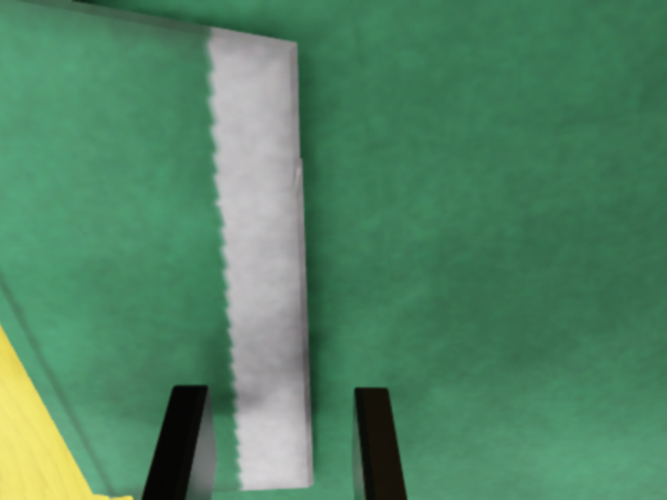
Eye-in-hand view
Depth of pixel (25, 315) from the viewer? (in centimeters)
12.0 cm

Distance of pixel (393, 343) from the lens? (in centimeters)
12.9 cm

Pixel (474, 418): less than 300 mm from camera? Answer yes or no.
yes

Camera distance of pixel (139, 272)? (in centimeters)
11.5 cm

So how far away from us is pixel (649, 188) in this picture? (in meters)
0.114 m

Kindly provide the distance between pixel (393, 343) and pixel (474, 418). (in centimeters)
2.9 cm

